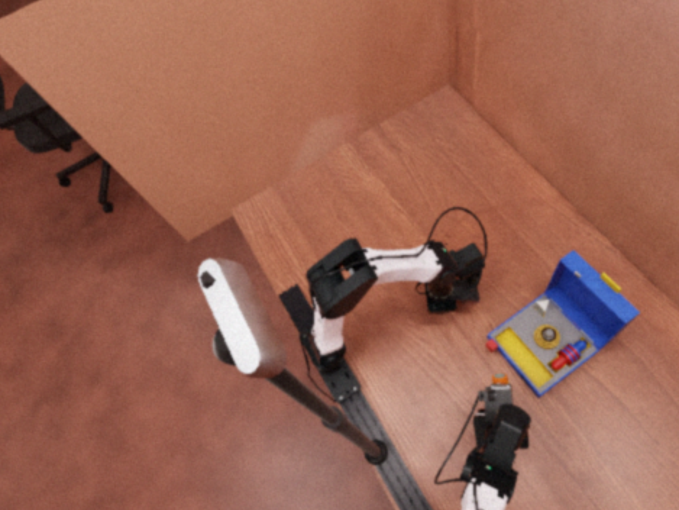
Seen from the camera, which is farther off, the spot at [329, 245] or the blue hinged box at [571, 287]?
spot at [329, 245]
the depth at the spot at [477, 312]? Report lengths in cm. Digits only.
121.6
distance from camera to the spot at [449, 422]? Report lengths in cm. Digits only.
111.3
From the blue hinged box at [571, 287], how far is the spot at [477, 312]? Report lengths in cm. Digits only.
23.1
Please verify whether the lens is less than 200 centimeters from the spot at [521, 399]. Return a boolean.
True
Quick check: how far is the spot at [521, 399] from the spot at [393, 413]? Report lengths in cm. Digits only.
30.1
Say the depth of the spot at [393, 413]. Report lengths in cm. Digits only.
114.8
